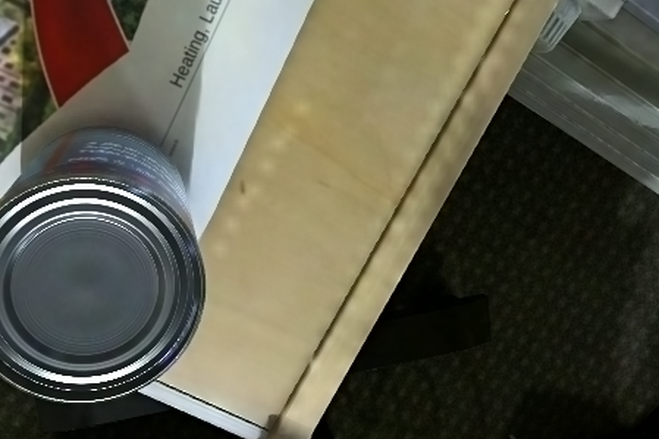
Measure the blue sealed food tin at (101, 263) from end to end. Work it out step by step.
Real size ≈ 9.6 cm
Opposite edges: (5, 380), (178, 171)
Apparent size = √((178 - 5)² + (380 - 171)²) = 271 px
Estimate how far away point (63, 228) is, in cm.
23.0
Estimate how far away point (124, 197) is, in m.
0.231
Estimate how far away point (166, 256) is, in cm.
23.6
